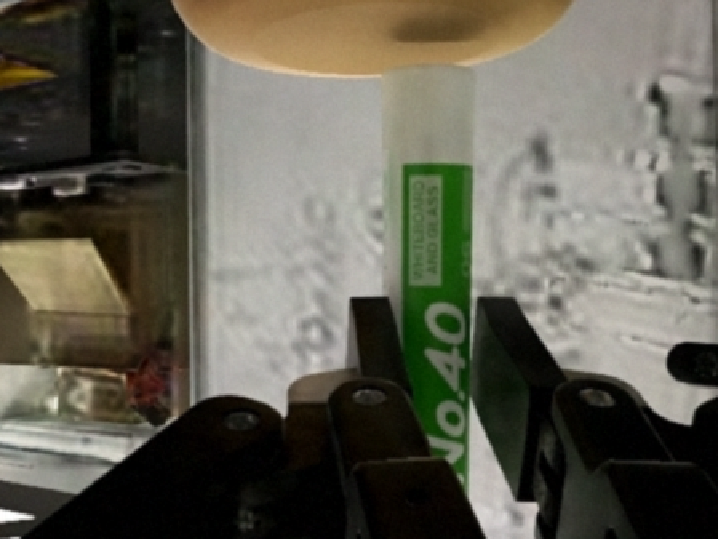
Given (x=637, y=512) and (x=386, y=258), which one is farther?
(x=386, y=258)

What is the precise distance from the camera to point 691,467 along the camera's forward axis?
10.5 cm

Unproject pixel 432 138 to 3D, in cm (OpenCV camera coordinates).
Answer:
(1.3, -2.4, 16.2)

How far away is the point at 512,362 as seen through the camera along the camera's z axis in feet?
0.47

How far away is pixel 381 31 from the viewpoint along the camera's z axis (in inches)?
6.50

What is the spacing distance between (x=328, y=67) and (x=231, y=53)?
22mm

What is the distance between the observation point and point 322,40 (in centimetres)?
17.0

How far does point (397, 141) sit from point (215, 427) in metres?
0.07

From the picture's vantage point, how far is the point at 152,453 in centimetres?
10.9

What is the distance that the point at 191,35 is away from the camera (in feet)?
5.46

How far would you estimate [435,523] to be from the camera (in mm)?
92

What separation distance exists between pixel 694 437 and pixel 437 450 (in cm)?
5.1

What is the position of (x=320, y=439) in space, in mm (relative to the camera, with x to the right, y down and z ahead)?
(-5, 24, 125)

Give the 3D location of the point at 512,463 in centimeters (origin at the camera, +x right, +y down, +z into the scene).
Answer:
(2.5, 3.2, 14.6)

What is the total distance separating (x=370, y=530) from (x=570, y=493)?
0.04m

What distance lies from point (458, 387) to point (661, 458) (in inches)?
2.18

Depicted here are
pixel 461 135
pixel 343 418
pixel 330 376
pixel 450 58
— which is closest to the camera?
pixel 343 418

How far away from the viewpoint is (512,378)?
0.475ft

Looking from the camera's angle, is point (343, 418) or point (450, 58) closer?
point (343, 418)

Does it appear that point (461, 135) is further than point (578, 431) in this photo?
Yes

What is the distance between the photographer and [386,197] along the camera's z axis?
0.551 feet

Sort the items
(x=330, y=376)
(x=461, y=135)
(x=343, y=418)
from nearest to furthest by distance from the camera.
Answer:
(x=343, y=418) < (x=330, y=376) < (x=461, y=135)
